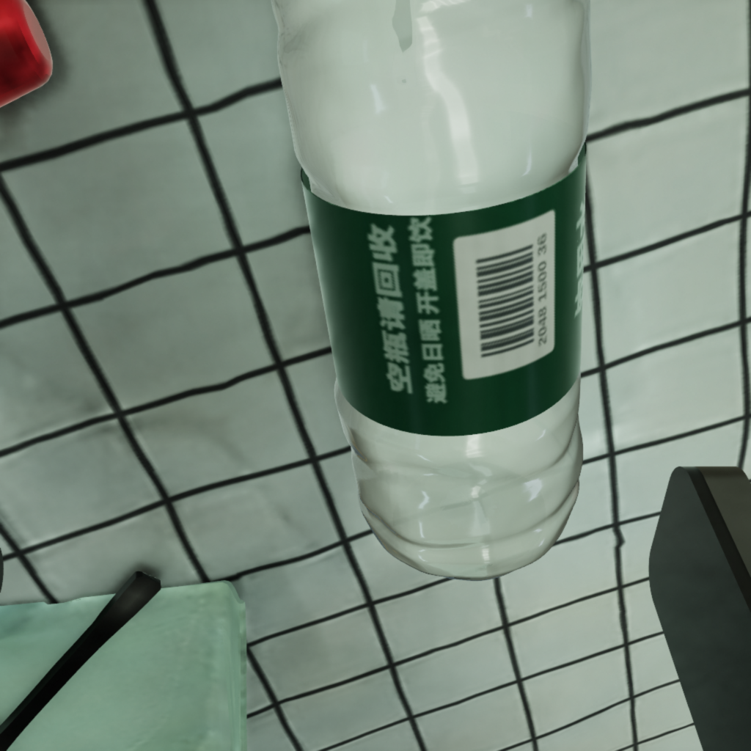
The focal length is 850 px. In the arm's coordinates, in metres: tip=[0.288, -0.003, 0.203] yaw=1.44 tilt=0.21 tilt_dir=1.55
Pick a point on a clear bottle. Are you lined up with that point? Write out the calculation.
Clear bottle: pixel (411, 87)
Where the gripper would land: (251, 172)
Gap right in the picture ≈ 0.025 m
Gap up in the picture ≈ 0.036 m
Picture right, in the arm's axes = (cos(yaw), sin(yaw)) = (cos(1.44), sin(1.44)) = (0.130, 0.991)
Picture up, in the arm's axes = (-sin(yaw), cos(yaw)) = (-0.991, 0.130)
Move = gap right × picture right + gap up × picture up = 0.025 × (0.130, 0.991) + 0.036 × (-0.991, 0.130) = (-0.032, 0.029) m
Goal = tip + move = (0.288, -0.003) + (-0.032, 0.029) = (0.256, 0.026) m
Distance to move = √((-0.032)² + 0.029²) = 0.043 m
Lined up (within 0.02 m)? 0.043 ≥ 0.02, so no
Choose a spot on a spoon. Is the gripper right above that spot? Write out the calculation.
Spoon: pixel (112, 615)
Where the gripper would land: (251, 172)
Gap right in the picture ≈ -0.057 m
Gap up in the picture ≈ -0.141 m
Picture right, in the arm's axes = (cos(yaw), sin(yaw)) = (cos(1.44), sin(1.44)) = (0.130, 0.991)
Picture up, in the arm's axes = (-sin(yaw), cos(yaw)) = (-0.991, 0.130)
Move = gap right × picture right + gap up × picture up = -0.057 × (0.130, 0.991) + (-0.141) × (-0.991, 0.130) = (0.132, -0.075) m
Goal = tip + move = (0.288, -0.003) + (0.132, -0.075) = (0.420, -0.078) m
Distance to move = √(0.132² + (-0.075)²) = 0.152 m
Lined up (within 0.02 m)? 0.152 ≥ 0.02, so no
